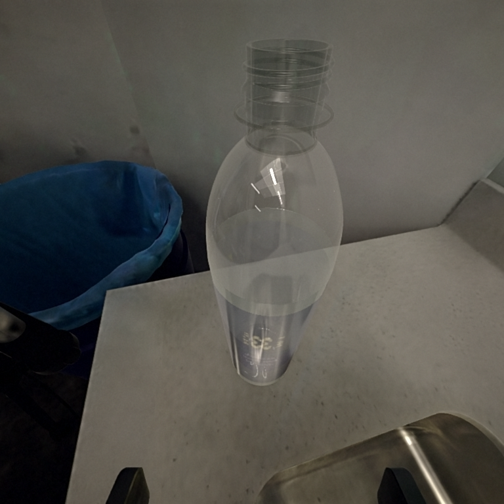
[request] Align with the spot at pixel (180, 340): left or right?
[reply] left
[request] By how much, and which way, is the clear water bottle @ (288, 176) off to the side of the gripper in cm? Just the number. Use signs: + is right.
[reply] 0.8
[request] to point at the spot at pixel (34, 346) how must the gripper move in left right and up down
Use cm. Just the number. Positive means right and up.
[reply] (-12.4, 1.6)
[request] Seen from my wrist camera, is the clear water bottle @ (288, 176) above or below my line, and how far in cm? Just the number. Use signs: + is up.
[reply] 10.5
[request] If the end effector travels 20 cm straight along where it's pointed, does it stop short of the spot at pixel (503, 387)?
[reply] no
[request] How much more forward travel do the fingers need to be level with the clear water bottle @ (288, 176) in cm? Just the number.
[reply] 1.8
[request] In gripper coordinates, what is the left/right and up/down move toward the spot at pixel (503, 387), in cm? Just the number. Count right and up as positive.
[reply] (28.7, -12.9)
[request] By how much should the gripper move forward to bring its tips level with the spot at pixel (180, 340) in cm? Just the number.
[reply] 17.6
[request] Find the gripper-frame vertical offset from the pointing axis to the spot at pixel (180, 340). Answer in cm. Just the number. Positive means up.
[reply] -10.2
